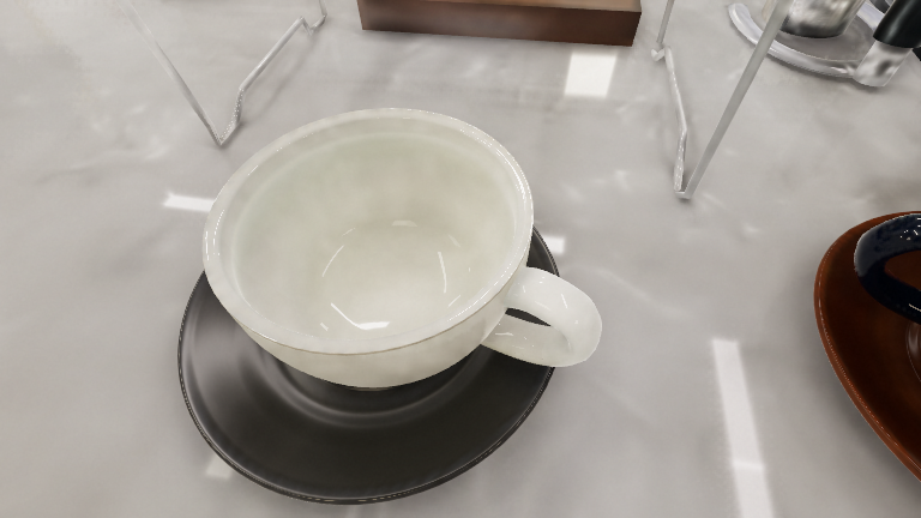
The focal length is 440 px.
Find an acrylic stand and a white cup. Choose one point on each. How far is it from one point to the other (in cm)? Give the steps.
Acrylic stand: pixel (145, 34), depth ~ 20.5 cm
White cup: pixel (292, 239), depth ~ 17.8 cm
Offset in the image plane ~ 12.5 cm
Depth offset = 20.5 - 17.8 = 2.7 cm
Total distance = sqrt(offset in the image plane**2 + depth offset**2) = sqrt(12.5**2 + 2.7**2) = 12.8 cm
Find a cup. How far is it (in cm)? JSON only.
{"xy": [872, 250], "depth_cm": 14.9}
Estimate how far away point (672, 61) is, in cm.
29.3
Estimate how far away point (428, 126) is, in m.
0.17
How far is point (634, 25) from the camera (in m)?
0.32
